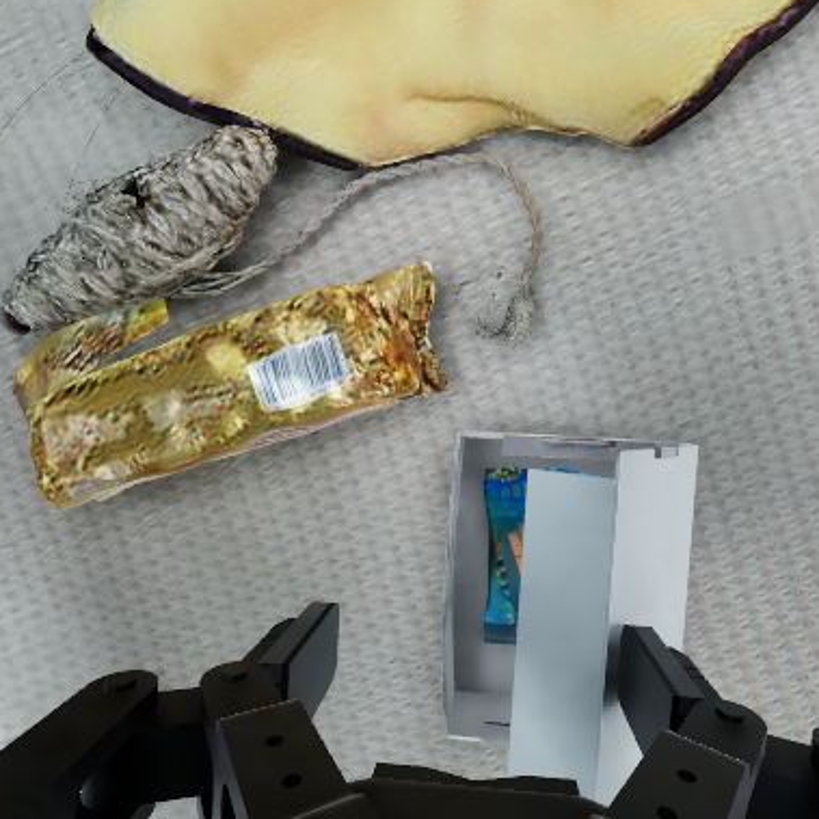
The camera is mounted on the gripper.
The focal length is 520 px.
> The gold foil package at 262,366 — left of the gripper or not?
yes
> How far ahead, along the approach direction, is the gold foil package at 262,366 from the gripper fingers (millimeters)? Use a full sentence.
The axial distance from the jaws to the gold foil package at 262,366 is 61 mm.
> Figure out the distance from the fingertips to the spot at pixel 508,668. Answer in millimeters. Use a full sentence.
The Euclidean distance from the gripper fingertips to the spot at pixel 508,668 is 121 mm.
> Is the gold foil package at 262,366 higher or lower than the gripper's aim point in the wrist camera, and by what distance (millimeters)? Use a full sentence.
Aligning the fingers with the gold foil package at 262,366, as seen in the wrist camera, takes a vertical move of 81 mm up.
